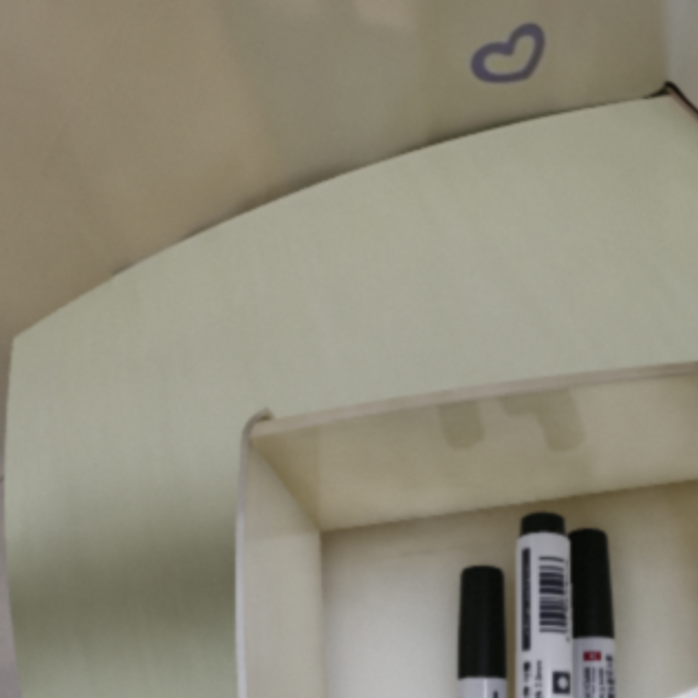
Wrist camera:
Which is closest to the camera between pixel (278, 575) and the black capped marker at (549, 628)? The black capped marker at (549, 628).
Pixel (644, 661) or pixel (604, 520), which one's closer? Pixel (644, 661).
Estimate depth: pixel (104, 597). Answer in inches. Approx. 12.9 inches.
Which of the two, pixel (304, 291) or pixel (692, 282), is further from the camera? Pixel (304, 291).
what depth is pixel (377, 688) at
Answer in inches. Approx. 7.2 inches.
